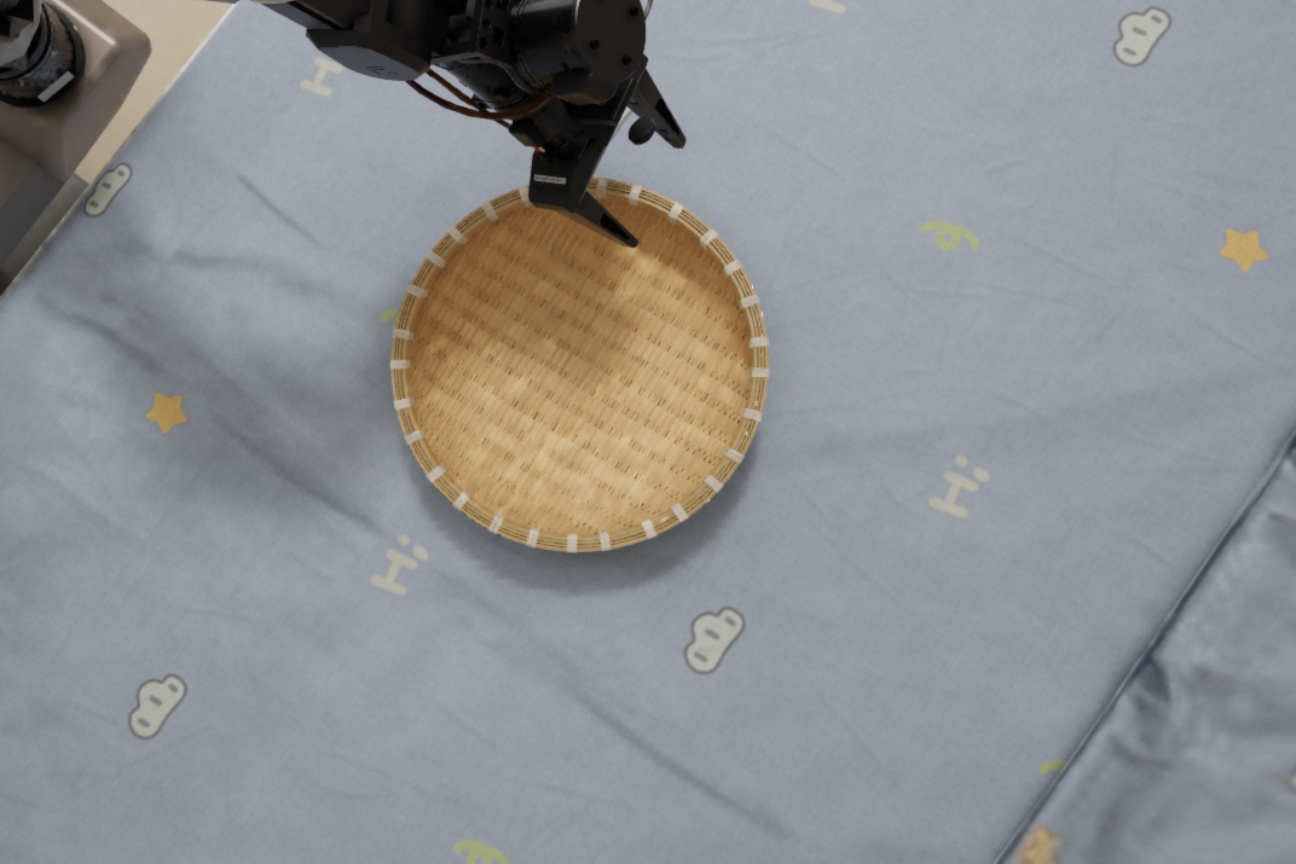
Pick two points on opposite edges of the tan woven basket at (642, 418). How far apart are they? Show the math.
Real span ~ 28.2 cm
Edge pixels: (391, 386), (768, 346)
Apparent span = sqrt((768 - 391)**2 + (386 - 346)**2) = 379 px
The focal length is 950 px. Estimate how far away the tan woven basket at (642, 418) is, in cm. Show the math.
Depth = focal length * real span / apparent span = 950 * 28.2 / 379 = 70.7 cm
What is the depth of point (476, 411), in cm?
77.4
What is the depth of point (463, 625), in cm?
75.9
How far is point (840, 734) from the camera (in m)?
0.724
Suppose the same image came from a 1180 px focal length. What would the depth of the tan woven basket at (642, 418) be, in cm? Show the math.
Depth = focal length * real span / apparent span = 1180 * 28.2 / 379 = 87.8 cm
